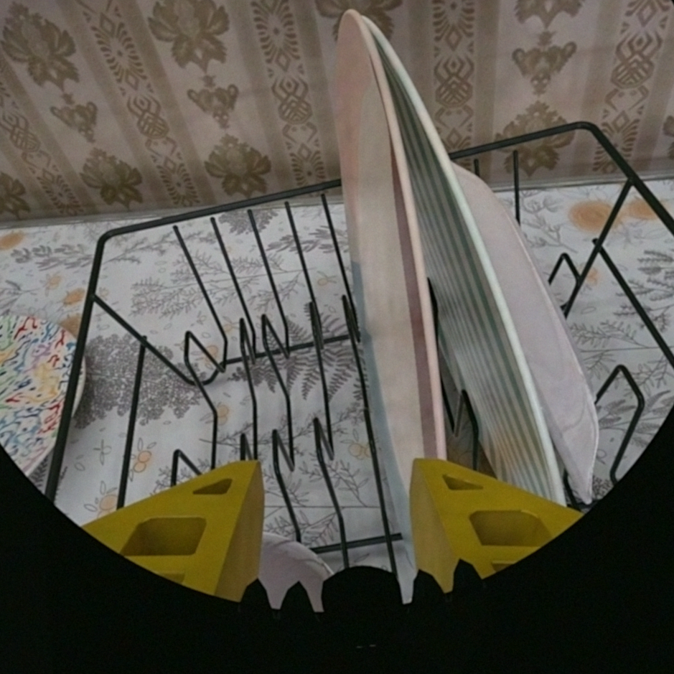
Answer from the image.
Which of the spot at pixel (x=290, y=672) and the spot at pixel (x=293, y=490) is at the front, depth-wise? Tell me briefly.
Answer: Going with the spot at pixel (x=290, y=672).
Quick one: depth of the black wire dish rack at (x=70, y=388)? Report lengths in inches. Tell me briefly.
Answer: Roughly 11.5 in from the viewpoint.
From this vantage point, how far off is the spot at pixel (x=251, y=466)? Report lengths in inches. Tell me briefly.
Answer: Somewhere near 4.0 in.
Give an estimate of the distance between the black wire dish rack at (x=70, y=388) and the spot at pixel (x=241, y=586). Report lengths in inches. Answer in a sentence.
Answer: I'd say 9.4 in.
